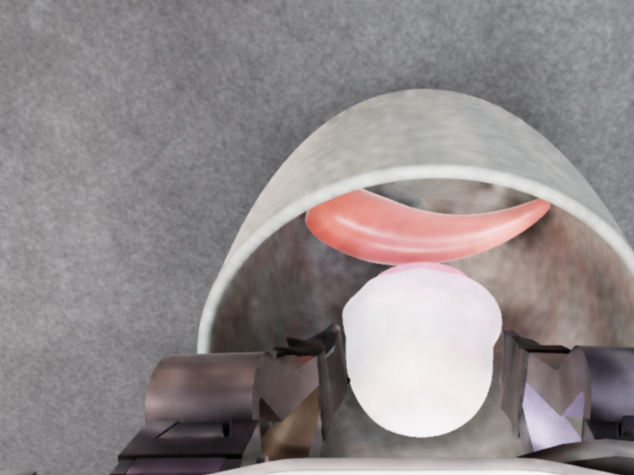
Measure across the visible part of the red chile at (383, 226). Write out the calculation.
Actual size: about 6.5 cm
Edges: (305, 222), (517, 235)
Size in pixels = sqrt((517 - 305)^2 + (235 - 222)^2) = 212 px
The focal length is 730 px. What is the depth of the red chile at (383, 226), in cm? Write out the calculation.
Depth = focal length * actual size / size in pixels = 730 * 6.5 / 212 = 22.4 cm
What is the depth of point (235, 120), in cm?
23.7
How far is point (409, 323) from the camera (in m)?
0.193
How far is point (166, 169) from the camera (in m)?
0.245
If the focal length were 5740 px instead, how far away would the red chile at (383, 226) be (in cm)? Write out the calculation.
Depth = focal length * actual size / size in pixels = 5740 * 6.5 / 212 = 176.0 cm
